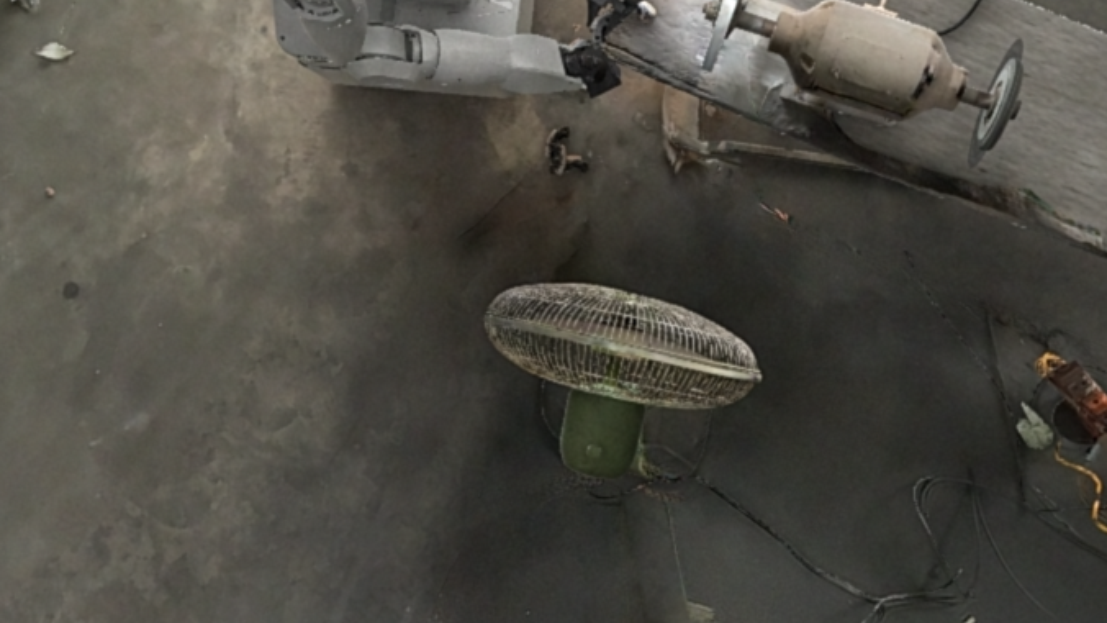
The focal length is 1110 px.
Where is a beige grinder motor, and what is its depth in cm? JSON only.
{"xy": [878, 71], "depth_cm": 182.2}
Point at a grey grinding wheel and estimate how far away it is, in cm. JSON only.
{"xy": [1011, 77], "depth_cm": 181.2}
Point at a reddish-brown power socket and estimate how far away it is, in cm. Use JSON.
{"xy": [1076, 409], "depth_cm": 224.1}
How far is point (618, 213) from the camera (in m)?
2.560
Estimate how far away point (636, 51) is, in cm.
211.0
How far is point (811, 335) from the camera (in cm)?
247.1
